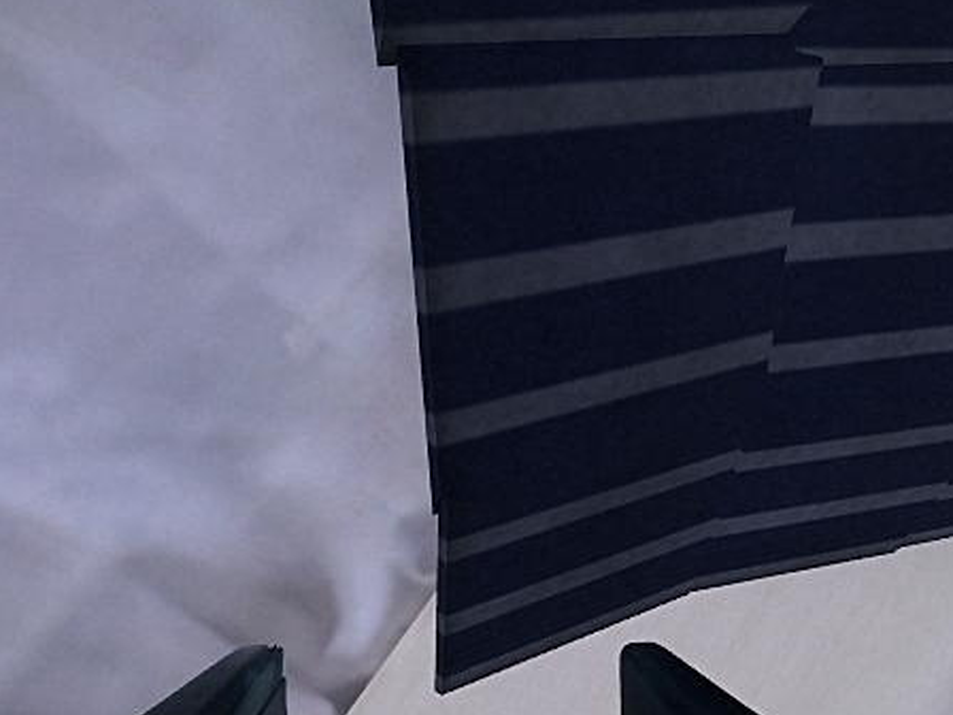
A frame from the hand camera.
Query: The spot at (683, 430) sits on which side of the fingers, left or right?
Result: Right, no doubt.
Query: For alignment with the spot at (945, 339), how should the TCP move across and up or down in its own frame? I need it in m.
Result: The sideways and vertical offset from the gripper's axis to the spot at (945, 339) is 0.113 m to the right and 0.062 m up.
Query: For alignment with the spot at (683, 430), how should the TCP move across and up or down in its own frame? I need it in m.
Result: The in-plane displacement from the gripper axis to the spot at (683, 430) amounts to 0.049 m to the right and 0.042 m up.
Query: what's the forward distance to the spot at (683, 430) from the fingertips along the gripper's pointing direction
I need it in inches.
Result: Close to 0.7 in.
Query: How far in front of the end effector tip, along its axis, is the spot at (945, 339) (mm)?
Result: About 26 mm, forward only.
